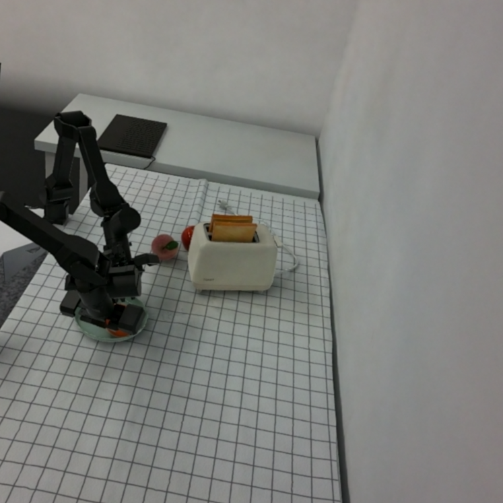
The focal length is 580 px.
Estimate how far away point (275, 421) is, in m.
1.258
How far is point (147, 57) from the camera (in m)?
2.502
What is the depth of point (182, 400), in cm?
127.0
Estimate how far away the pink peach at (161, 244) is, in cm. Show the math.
Physical size ≈ 7.6 cm
Endpoints: (154, 237), (173, 256)
Size in pixels = √((173 - 154)² + (256 - 237)²) = 27 px
Depth = focal length × physical size / size in pixels = 580 × 7.6 / 27 = 163.3 cm
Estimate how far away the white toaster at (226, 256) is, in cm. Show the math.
Physical size ≈ 25.0 cm
Endpoints: (187, 256), (276, 257)
Size in pixels = √((276 - 187)² + (257 - 256)²) = 89 px
Depth = focal length × physical size / size in pixels = 580 × 25.0 / 89 = 162.9 cm
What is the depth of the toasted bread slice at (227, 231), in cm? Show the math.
Physical size ≈ 11.2 cm
Endpoints: (212, 231), (254, 233)
Size in pixels = √((254 - 212)² + (233 - 231)²) = 42 px
Depth = focal length × physical size / size in pixels = 580 × 11.2 / 42 = 154.7 cm
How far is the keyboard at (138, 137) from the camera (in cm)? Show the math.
Physical size ≈ 22.2 cm
Endpoints: (103, 131), (159, 141)
Size in pixels = √((159 - 103)² + (141 - 131)²) = 57 px
Depth = focal length × physical size / size in pixels = 580 × 22.2 / 57 = 225.9 cm
